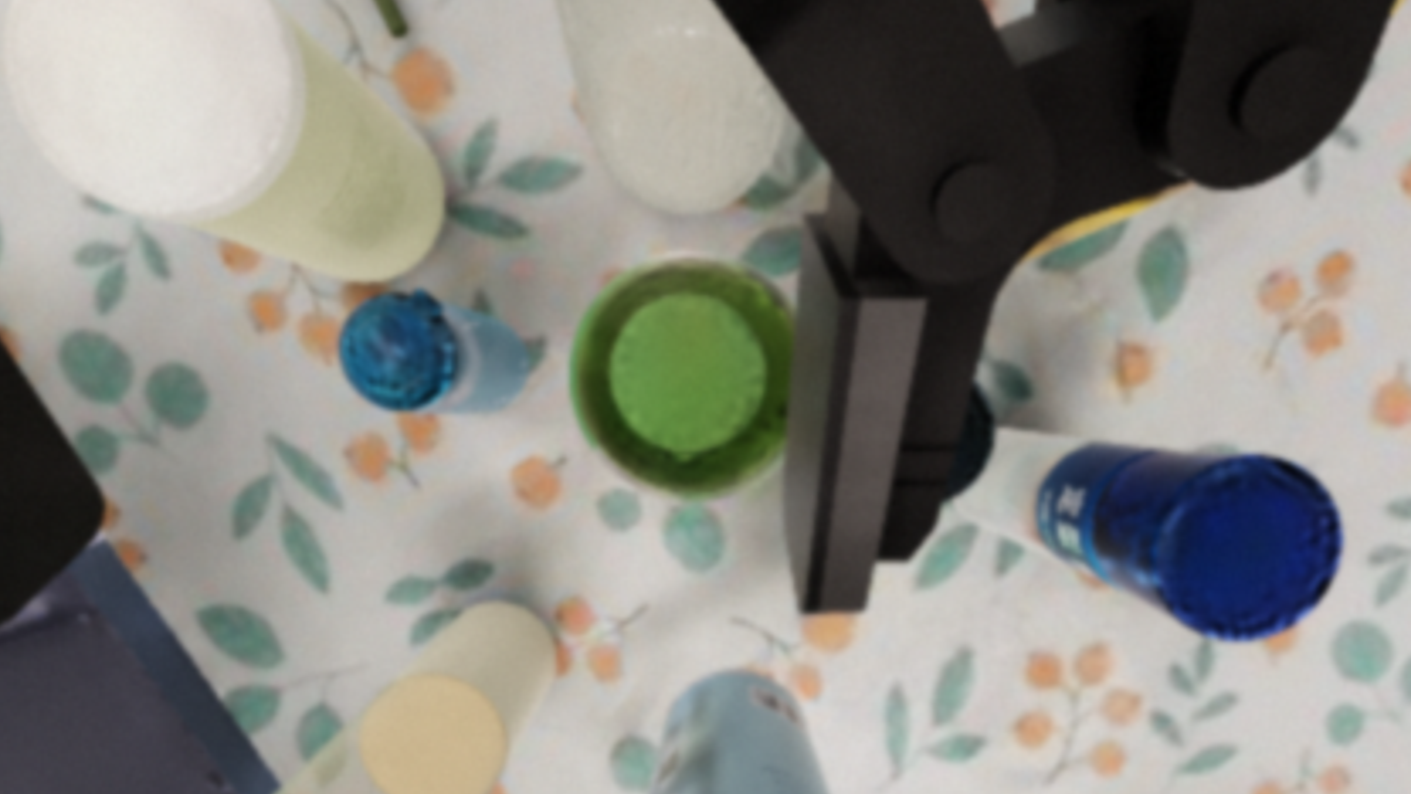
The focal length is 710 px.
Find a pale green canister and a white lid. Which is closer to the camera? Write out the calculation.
Pale green canister: at (381, 205), depth ≈ 27.0 cm
White lid: at (205, 96), depth ≈ 20.1 cm
Comparison: 20.1 < 27.0
Closer to the camera: white lid
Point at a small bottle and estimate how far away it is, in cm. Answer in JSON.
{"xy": [503, 378], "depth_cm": 29.6}
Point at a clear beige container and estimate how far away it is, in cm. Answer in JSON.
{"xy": [442, 707], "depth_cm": 24.4}
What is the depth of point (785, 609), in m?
0.35
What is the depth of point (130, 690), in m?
0.49
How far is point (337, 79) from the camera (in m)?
0.23
